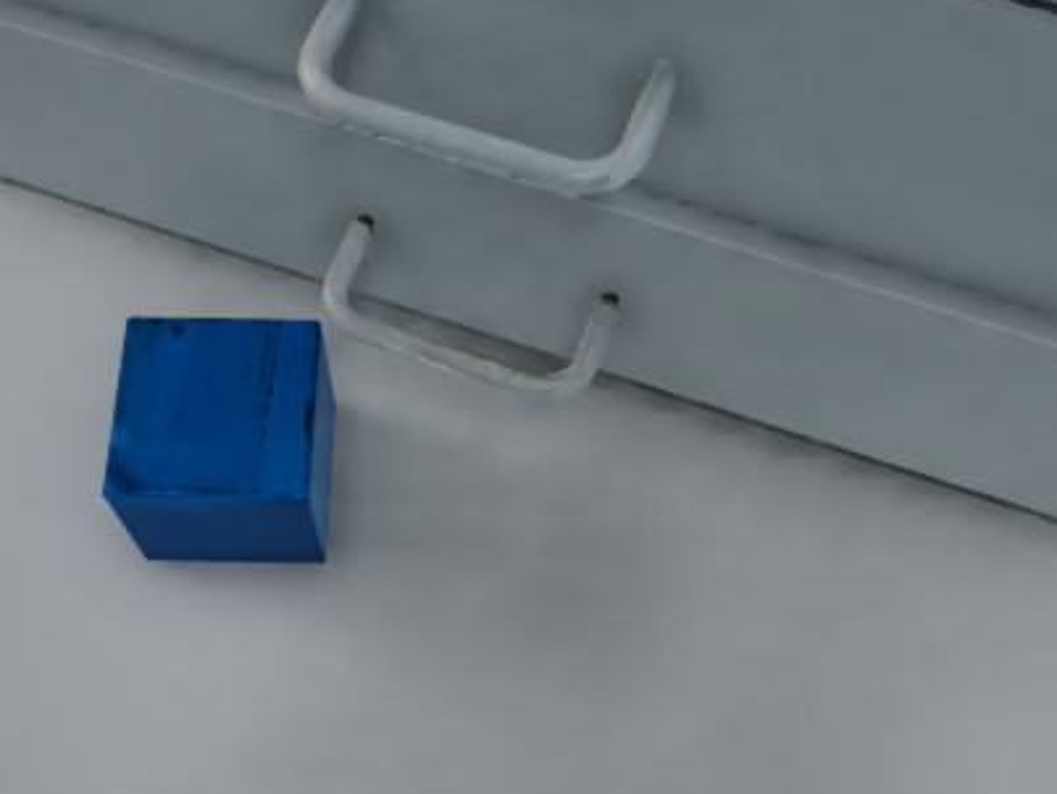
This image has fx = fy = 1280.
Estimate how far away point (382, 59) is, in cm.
26.6
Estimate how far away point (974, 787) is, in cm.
31.7
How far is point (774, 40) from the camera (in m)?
0.223
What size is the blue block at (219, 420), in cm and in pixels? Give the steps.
True size ≈ 6.5 cm
Edges: (217, 562), (221, 318)
Apparent size = √((221 − 217)² + (562 − 318)²) = 244 px
